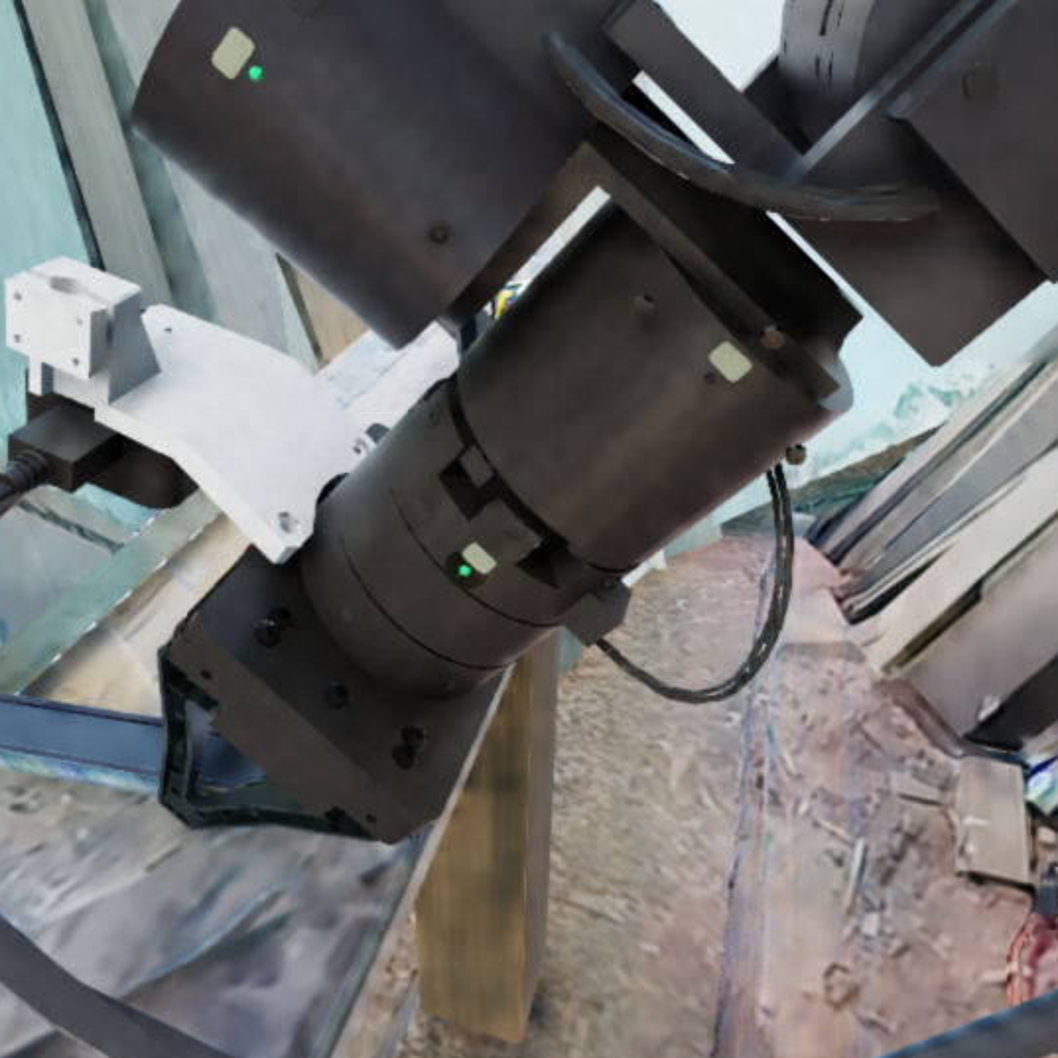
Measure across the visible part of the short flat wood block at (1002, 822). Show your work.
Actual span ≈ 7.2 cm
Edge pixels: (956, 822), (1028, 822)
Apparent span = 1028 − 956 = 72 px
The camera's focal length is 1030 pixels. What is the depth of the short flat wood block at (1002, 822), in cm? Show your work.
Depth = focal length × actual span ÷ apparent span = 1030 × 7.2 ÷ 72 = 103.0 cm
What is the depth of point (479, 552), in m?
0.20
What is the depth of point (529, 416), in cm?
18.2
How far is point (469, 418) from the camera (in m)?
0.19
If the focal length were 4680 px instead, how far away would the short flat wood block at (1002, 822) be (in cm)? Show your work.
Depth = focal length × actual span ÷ apparent span = 4680 × 7.2 ÷ 72 = 468.0 cm
